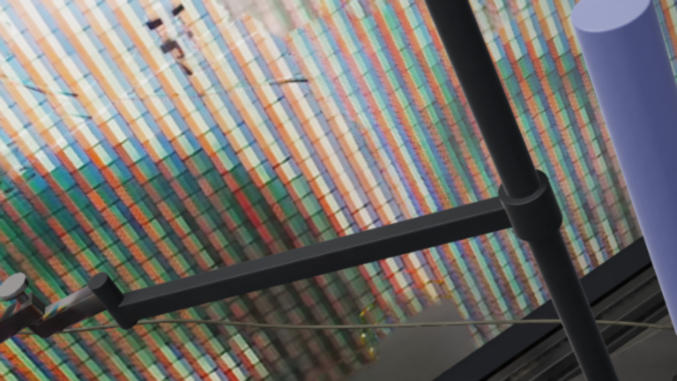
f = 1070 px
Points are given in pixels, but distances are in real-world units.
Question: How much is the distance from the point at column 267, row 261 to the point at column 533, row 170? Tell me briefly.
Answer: About 28.6 centimeters.

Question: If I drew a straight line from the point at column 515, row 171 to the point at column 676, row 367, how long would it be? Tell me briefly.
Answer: ~43.4 centimeters

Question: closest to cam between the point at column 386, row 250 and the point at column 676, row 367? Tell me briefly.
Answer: Looks like the point at column 386, row 250.

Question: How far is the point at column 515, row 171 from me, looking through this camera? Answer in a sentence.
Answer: The point at column 515, row 171 sits about 95.7 centimeters away.

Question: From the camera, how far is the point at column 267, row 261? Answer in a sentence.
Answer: Its depth is about 108.0 centimeters.

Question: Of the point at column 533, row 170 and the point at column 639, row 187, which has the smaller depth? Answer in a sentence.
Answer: That's the point at column 639, row 187.

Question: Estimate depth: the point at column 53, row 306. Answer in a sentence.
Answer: That's 114.8 centimeters.

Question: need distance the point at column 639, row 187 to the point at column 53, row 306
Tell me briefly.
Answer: Close to 81.1 centimeters.

